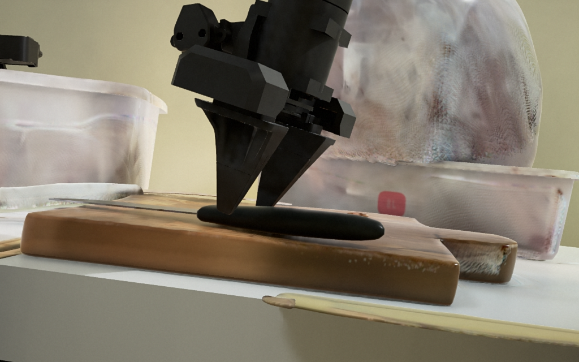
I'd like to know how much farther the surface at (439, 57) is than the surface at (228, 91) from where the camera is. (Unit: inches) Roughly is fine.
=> ~11 inches
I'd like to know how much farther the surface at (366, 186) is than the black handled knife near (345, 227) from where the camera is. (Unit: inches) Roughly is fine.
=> ~12 inches
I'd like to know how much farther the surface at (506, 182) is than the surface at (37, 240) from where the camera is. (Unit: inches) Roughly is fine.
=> ~10 inches
